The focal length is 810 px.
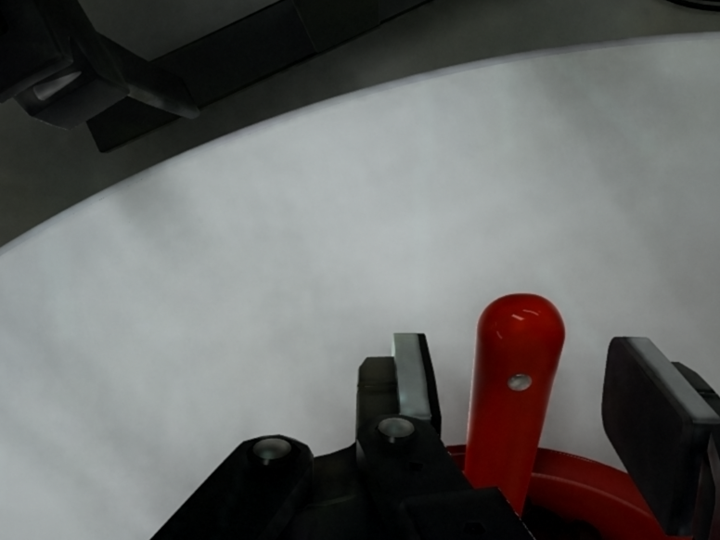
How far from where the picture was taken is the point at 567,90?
24.1 centimetres

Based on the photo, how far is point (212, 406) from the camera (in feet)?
0.83

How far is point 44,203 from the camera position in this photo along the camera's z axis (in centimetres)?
98.9

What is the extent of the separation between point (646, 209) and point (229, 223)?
0.13 meters

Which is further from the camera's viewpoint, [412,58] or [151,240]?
[412,58]

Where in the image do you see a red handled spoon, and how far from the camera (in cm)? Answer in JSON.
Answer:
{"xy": [508, 355], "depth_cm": 15.8}

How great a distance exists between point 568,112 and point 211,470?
156 mm

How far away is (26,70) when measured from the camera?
7.42 inches

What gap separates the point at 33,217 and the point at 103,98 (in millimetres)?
838

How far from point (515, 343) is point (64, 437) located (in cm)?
16.2

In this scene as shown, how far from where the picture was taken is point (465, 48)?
965 mm

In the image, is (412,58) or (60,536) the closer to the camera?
(60,536)

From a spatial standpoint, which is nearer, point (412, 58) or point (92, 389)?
point (92, 389)

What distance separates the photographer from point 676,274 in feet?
0.81

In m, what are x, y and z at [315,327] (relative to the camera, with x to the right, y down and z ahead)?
(-0.014, 0.018, 0.250)

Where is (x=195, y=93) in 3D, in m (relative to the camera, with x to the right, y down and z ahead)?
(-0.183, -0.197, 0.899)

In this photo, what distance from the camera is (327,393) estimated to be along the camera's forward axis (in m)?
0.25

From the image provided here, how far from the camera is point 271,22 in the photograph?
2.915ft
